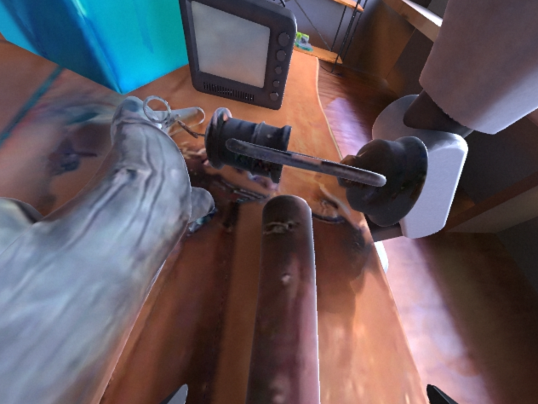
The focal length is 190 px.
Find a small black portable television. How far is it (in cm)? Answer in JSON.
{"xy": [219, 44], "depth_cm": 33.0}
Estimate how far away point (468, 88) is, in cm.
28.1
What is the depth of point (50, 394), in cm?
9.6
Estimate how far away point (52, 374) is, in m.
0.098
